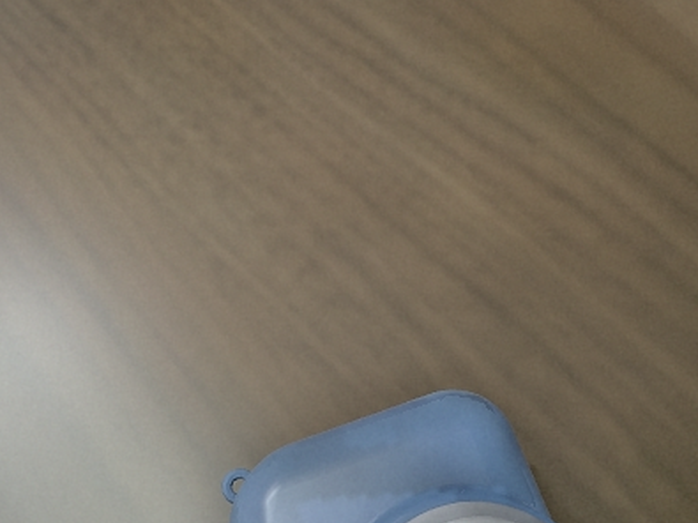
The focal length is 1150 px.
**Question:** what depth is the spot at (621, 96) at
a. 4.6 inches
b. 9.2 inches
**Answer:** b

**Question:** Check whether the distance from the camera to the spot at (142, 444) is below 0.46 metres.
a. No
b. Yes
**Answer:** b

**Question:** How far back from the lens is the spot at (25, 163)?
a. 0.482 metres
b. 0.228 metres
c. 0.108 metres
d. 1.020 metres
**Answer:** b

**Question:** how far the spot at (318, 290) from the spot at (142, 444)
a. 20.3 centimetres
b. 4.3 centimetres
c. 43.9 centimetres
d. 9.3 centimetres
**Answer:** b

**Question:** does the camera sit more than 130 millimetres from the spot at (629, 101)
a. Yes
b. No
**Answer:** a

